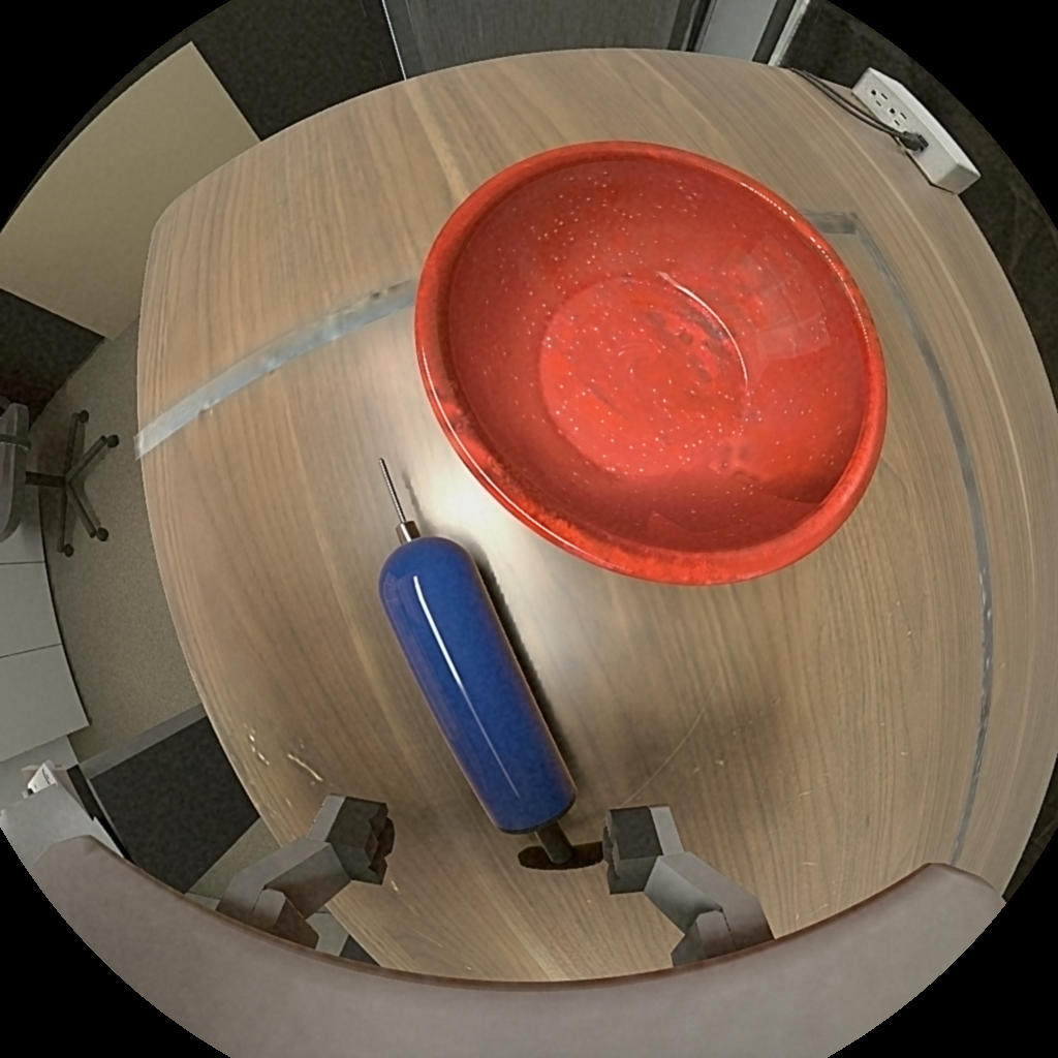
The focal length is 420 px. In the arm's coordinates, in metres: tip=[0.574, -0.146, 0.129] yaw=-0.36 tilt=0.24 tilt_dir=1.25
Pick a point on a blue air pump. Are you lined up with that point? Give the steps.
Blue air pump: at (485, 712)
Spot straight below the gripper: (504, 755)
Offset right in the image ~ -0.006 m
Offset up in the image ~ 0.016 m
Image right, in the arm's axes = (cos(yaw), sin(yaw)) = (cos(-0.36), sin(-0.36)) = (0.936, -0.352)
Image up, in the arm's axes = (-sin(yaw), cos(yaw)) = (0.352, 0.936)
Move = offset right * image right + offset up * image up = -0.006 * (0.936, -0.352) + 0.016 * (0.352, 0.936) = (0.000, 0.017) m
Goal = tip + move = (0.574, -0.146) + (0.000, 0.017) = (0.574, -0.129) m
Distance to move = sqrt(0.000**2 + 0.017**2) = 0.017 m
Lined up (within 0.02 m)? 0.017 < 0.02, so yes
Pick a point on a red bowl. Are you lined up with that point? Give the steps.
Red bowl: at (593, 299)
Spot straight below the gripper: (504, 755)
Offset right in the image ~ 0.035 m
Offset up in the image ~ 0.172 m
Image right, in the arm's axes = (cos(yaw), sin(yaw)) = (cos(-0.36), sin(-0.36)) = (0.936, -0.352)
Image up, in the arm's axes = (-sin(yaw), cos(yaw)) = (0.352, 0.936)
Move = offset right * image right + offset up * image up = 0.035 * (0.936, -0.352) + 0.172 * (0.352, 0.936) = (0.093, 0.149) m
Goal = tip + move = (0.574, -0.146) + (0.093, 0.149) = (0.667, 0.003) m
Distance to move = sqrt(0.093**2 + 0.149**2) = 0.176 m
Lined up (within 0.02 m)? 0.176 >= 0.02, so no
